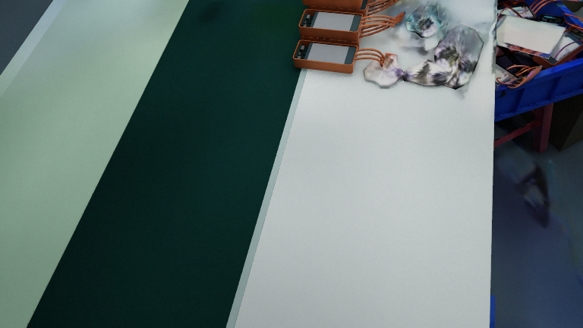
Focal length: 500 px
[request] How far does the open orange power bank seen at x=326, y=61 sit from the spot at pixel x=524, y=137? Round it. Tell me briefly.
[reply] Approximately 4 ft.
[request] The dark red stand seen at x=541, y=130 is it farther from camera than the open orange power bank seen at x=326, y=61? Answer yes or no.
[reply] yes
[request] Using depth, how far is the spot at pixel x=514, y=306 from the white sheet seen at x=518, y=39? Round it. Answer in a sentence.
[reply] That's roughly 3 ft.
